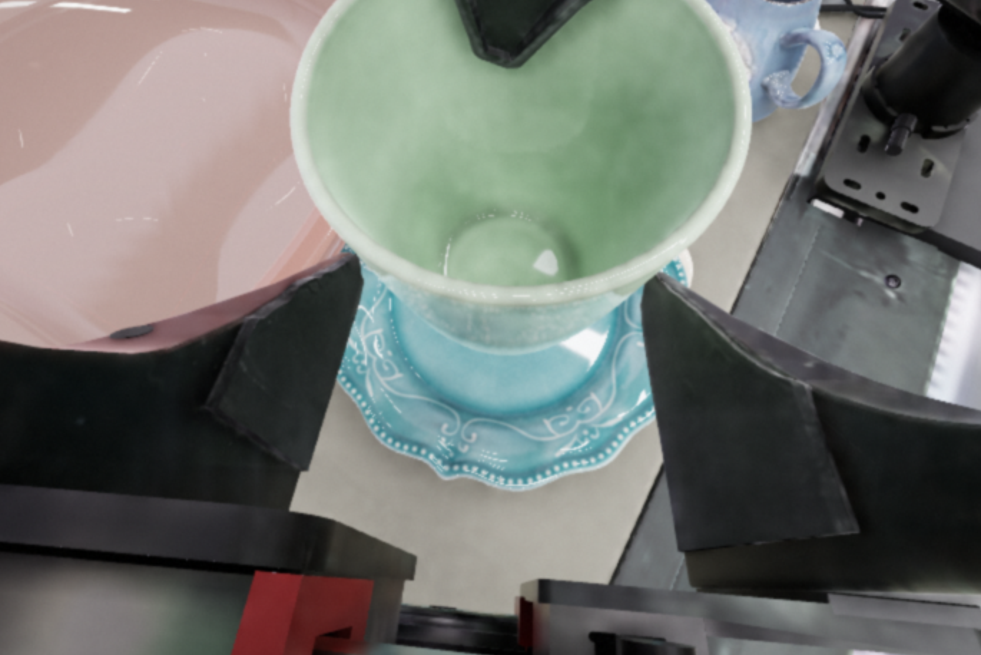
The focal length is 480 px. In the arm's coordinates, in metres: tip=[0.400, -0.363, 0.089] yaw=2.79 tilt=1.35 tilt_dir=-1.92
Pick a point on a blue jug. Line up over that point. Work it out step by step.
Blue jug: at (758, 6)
Going straight down, the gripper lands at: (499, 288)
Offset right in the image ≈ 0.149 m
Offset up in the image ≈ 0.219 m
Image right, in the arm's axes = (cos(yaw), sin(yaw)) = (cos(2.79), sin(2.79)) = (-0.939, 0.344)
Image up, in the arm's axes = (-sin(yaw), cos(yaw)) = (-0.344, -0.939)
Move = offset right · image right + offset up · image up = 0.149 · (-0.939, 0.344) + 0.219 · (-0.344, -0.939) = (-0.215, -0.154) m
Goal = tip + move = (0.400, -0.363) + (-0.215, -0.154) = (0.185, -0.517) m
Distance to move = √((-0.215)² + (-0.154)²) = 0.264 m
Lined up before the move (within 0.02 m)? 0.264 ≥ 0.02, so no
